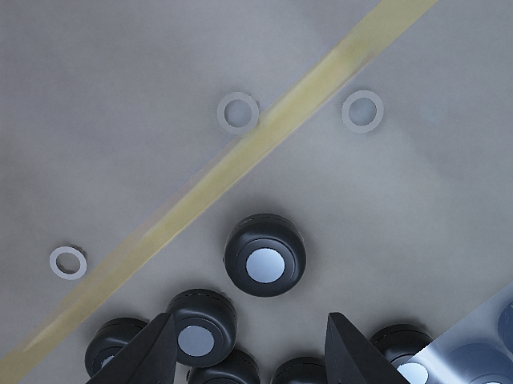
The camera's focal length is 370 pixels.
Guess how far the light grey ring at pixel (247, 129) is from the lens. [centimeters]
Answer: 12.5 cm
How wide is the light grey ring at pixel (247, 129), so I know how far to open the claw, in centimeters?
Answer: 1.4 cm
